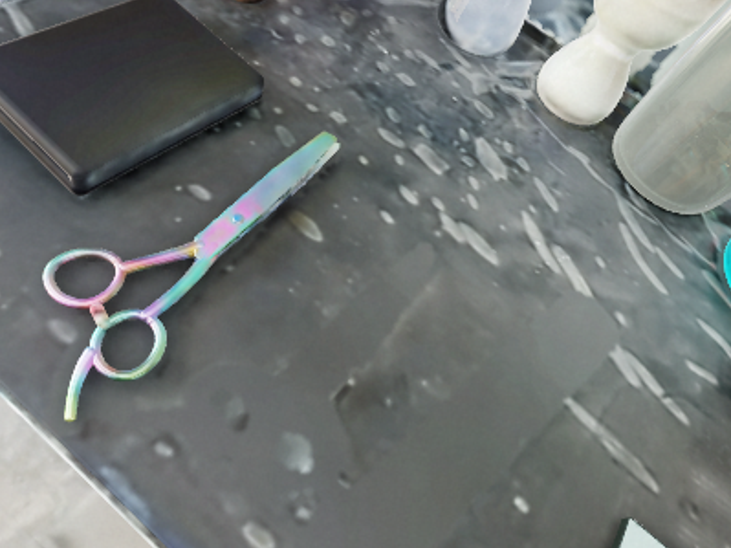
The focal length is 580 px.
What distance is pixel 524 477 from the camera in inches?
9.09

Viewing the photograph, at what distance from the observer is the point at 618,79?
34.3cm

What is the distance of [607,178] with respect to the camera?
350 millimetres

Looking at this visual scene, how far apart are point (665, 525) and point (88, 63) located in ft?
1.019

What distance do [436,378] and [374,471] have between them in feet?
0.159

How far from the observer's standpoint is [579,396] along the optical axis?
0.853ft

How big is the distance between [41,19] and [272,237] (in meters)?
0.159

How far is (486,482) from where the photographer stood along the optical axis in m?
0.224

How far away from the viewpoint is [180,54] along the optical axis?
0.881 ft

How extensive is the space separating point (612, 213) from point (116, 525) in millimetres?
1071

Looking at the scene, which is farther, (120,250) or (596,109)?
(596,109)

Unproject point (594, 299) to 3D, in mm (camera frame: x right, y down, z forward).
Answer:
(114, 13, 294)

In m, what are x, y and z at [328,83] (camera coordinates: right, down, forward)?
(-0.020, -0.104, 0.314)

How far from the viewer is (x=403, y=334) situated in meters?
0.247

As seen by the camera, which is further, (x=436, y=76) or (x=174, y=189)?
(x=436, y=76)

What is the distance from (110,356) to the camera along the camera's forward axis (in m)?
0.202

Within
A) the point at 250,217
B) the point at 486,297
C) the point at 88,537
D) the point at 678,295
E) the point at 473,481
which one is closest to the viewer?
the point at 473,481
